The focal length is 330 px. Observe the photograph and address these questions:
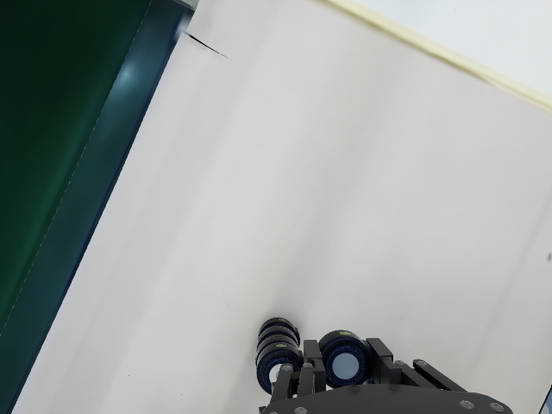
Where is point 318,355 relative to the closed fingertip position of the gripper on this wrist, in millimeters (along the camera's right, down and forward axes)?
(-16, -8, -17)

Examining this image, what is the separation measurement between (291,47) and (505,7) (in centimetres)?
16.6

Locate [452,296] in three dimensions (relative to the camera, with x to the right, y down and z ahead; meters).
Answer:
(0.136, 0.069, 0.256)

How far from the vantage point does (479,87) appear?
252 mm

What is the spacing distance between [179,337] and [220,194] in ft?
0.368

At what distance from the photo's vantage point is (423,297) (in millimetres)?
255

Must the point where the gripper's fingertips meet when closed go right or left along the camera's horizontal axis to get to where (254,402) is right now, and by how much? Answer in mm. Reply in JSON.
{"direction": "left", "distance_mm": 54}

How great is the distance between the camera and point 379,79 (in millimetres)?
250

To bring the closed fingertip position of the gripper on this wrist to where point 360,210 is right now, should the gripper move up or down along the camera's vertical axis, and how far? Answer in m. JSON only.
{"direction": "up", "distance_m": 0.080}

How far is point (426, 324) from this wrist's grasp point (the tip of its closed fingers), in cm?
10.8

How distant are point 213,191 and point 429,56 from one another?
192 mm

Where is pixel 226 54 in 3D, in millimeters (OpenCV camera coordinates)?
(-36, -112, 244)

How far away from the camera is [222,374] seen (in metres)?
0.252

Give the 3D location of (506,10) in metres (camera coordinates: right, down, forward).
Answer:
(0.175, -0.149, 0.251)

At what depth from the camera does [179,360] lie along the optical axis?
251 millimetres

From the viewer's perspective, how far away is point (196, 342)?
0.822ft

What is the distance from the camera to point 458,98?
252 millimetres

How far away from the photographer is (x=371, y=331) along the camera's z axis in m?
0.255

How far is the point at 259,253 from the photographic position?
0.250m

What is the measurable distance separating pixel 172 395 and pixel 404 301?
19.0cm

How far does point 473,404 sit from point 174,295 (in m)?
0.196

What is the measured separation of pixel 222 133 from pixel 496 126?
0.208 meters
